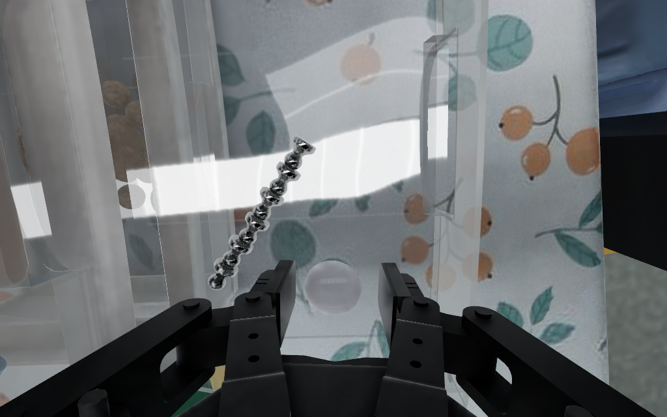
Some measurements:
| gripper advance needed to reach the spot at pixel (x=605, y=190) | 25.5cm |
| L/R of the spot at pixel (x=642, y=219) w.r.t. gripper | right |
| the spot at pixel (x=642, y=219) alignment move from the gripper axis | 32.0cm right; 1.7cm down |
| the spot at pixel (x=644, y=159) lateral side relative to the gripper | right |
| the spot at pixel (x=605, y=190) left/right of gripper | right |
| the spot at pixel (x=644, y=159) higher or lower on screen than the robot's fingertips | higher |
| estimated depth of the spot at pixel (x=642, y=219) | 35.3cm |
